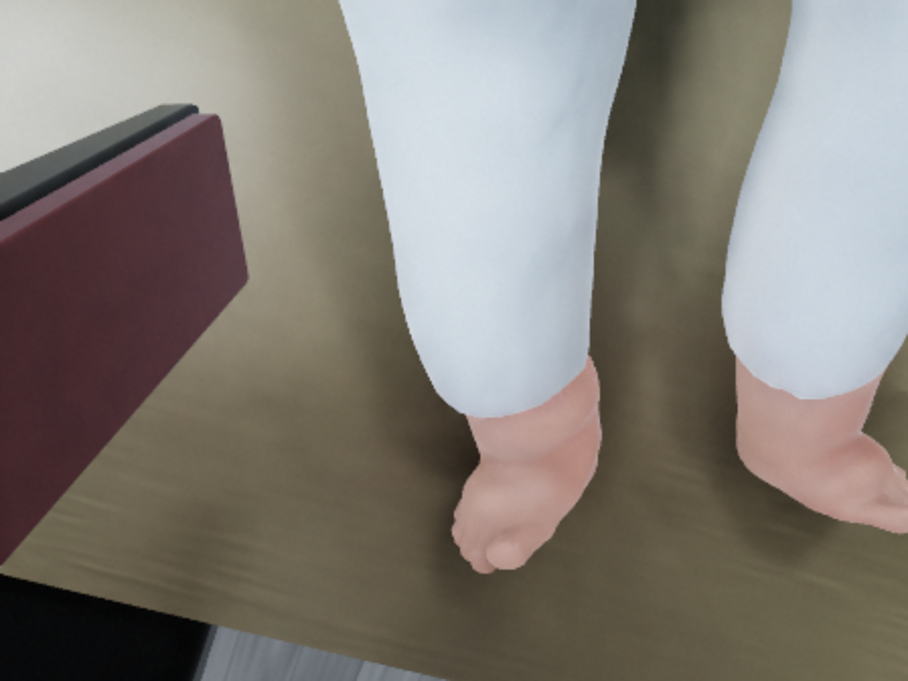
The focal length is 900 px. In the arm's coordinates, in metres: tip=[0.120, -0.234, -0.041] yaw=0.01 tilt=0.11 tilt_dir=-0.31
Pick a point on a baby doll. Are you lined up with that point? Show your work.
Baby doll: pixel (503, 175)
Spot straight below the gripper: (553, 77)
Gap right in the image ≈ -0.010 m
Gap up in the image ≈ -0.020 m
Image right, in the arm's axes = (cos(yaw), sin(yaw)) = (cos(0.01), sin(0.01)) = (1.000, 0.010)
Image up, in the arm's axes = (-sin(yaw), cos(yaw)) = (-0.010, 1.000)
Move = gap right * image right + gap up * image up = -0.010 * (1.000, 0.010) + (-0.020) * (-0.010, 1.000) = (-0.010, -0.020) m
New position = tip + move = (0.120, -0.234) + (-0.010, -0.020) = (0.110, -0.254) m
Length of the move = sqrt((-0.010)^2 + (-0.020)^2) = 0.022 m
Lined up (within 0.02 m)? 0.022 >= 0.02, so no
